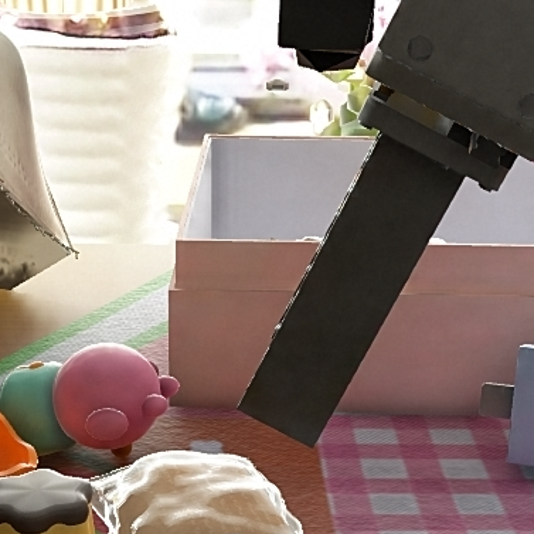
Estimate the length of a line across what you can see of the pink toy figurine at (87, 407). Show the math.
Physical size ≈ 3.5 cm
Edges: (87, 446), (89, 345)
Size in pixels = √((89 - 87)² + (446 - 345)²) = 101 px
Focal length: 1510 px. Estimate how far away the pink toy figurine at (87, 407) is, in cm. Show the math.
Depth = focal length × physical size / size in pixels = 1510 × 3.5 / 101 = 52.3 cm
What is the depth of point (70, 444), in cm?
54.3
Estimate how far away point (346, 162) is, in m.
0.74
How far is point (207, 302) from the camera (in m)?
0.57
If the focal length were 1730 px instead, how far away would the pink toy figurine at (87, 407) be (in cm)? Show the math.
Depth = focal length × physical size / size in pixels = 1730 × 3.5 / 101 = 60.0 cm
